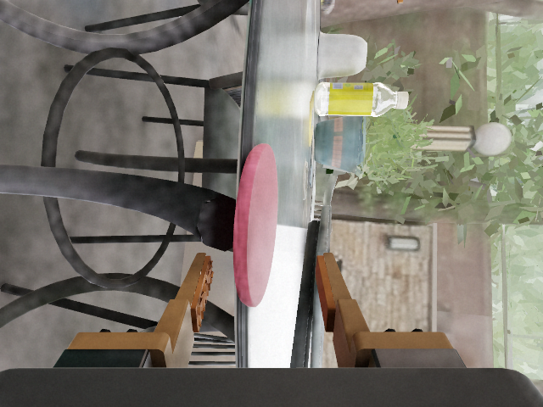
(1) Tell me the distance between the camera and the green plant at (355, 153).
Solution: 30.5 inches.
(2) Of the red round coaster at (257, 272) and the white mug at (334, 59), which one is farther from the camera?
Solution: The white mug.
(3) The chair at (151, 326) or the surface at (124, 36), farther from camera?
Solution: The chair at (151, 326).
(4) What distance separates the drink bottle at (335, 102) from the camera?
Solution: 26.4 inches.
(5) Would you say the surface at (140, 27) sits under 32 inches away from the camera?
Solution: No.
